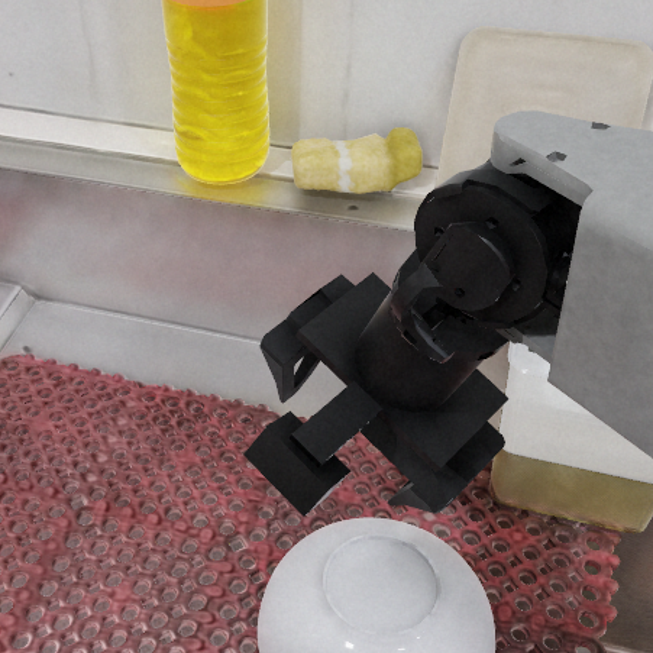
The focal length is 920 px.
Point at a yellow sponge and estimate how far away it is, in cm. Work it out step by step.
Location: (326, 162)
Edges: (292, 171), (422, 155)
Span in pixels = sqrt((422 - 292)^2 + (171 - 155)^2) = 131 px
Physical span ≈ 10.8 cm
Distance = focal length * physical span / span in pixels = 920 * 10.8 / 131 = 75.8 cm
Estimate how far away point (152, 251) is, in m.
0.864
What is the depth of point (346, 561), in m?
0.647
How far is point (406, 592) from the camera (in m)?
0.628
